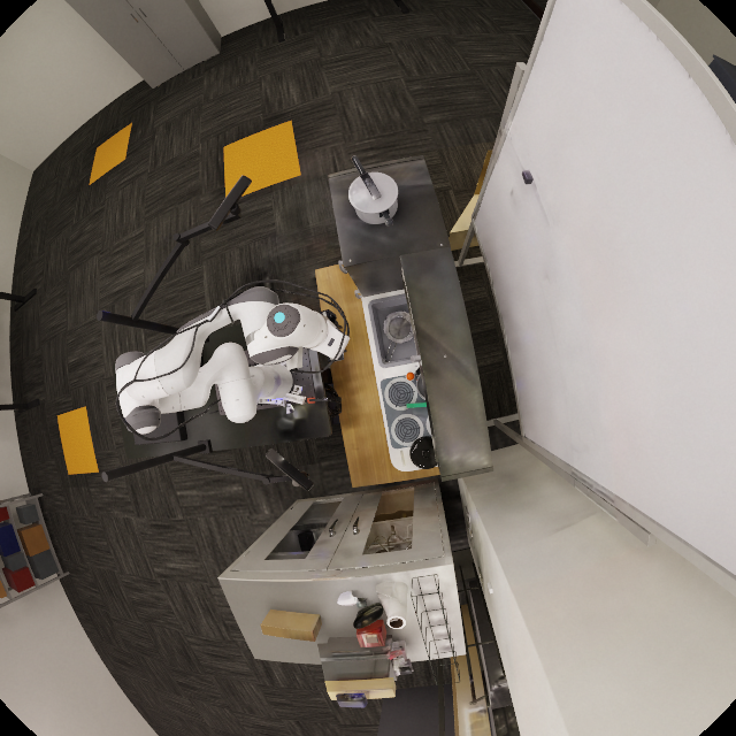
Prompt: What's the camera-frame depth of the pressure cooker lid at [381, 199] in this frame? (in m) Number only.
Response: 0.78

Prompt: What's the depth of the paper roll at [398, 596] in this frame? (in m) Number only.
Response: 0.90

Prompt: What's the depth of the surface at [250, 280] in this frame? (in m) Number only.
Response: 2.16

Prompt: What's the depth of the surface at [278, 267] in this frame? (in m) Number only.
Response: 2.13

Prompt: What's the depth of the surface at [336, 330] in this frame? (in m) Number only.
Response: 0.79

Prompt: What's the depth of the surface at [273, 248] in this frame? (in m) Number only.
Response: 2.14

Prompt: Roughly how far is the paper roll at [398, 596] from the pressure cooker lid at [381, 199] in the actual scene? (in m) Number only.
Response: 1.14

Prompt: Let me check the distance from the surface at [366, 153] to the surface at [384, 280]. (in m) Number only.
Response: 1.59

